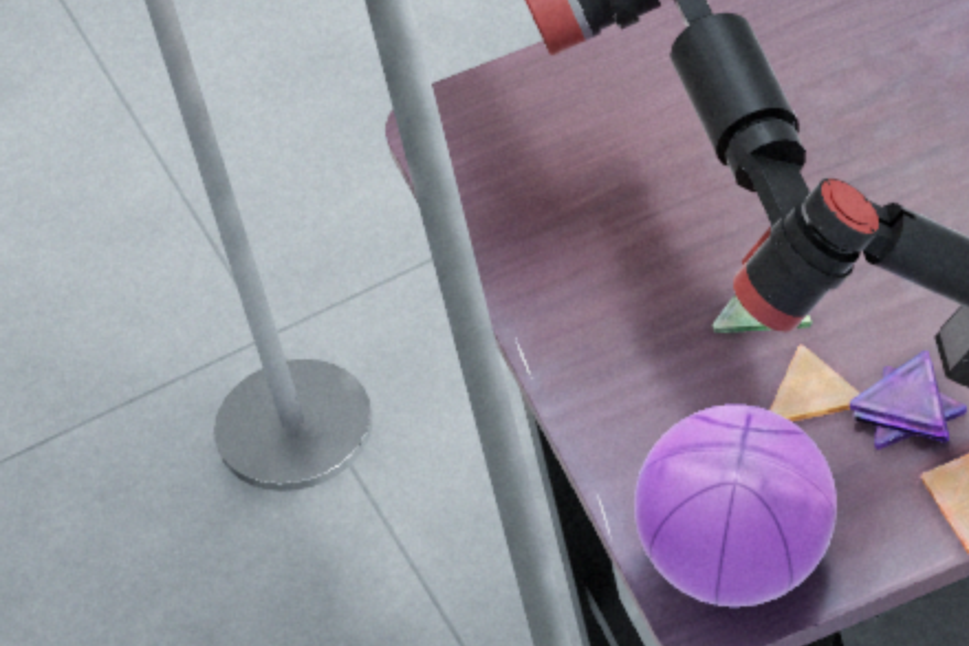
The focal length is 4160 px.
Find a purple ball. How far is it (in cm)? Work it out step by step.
Position in the image: (760, 490)
Edge pixels: (634, 505), (836, 505)
Size in the image = 836 − 634 = 202 px
True size ≈ 13.5 cm
Distance = focal length × true size / size in the image = 4160 × 13.5 / 202 = 278.0 cm
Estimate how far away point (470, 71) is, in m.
3.166
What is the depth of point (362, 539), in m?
3.845
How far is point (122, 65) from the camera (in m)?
4.239
